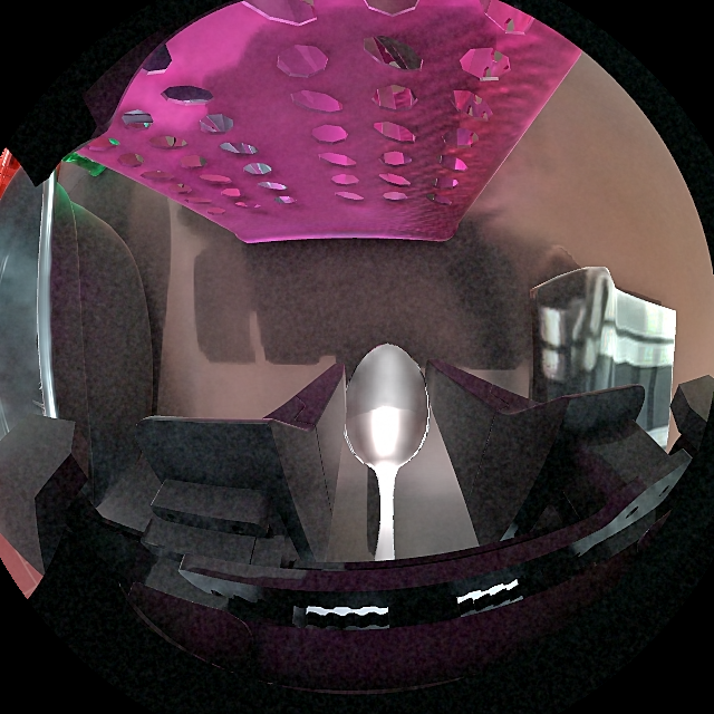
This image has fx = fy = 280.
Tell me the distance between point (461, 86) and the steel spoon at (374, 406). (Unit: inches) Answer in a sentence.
That's roughly 4.4 in.

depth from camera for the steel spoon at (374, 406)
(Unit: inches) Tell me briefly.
Roughly 4.6 in from the viewpoint.

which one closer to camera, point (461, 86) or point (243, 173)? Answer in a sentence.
Point (461, 86) is closer.

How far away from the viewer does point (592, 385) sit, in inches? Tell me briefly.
4.4 in.

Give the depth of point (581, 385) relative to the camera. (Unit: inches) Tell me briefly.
Maybe 4.4 in.

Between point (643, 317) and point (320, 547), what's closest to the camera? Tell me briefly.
Point (320, 547).

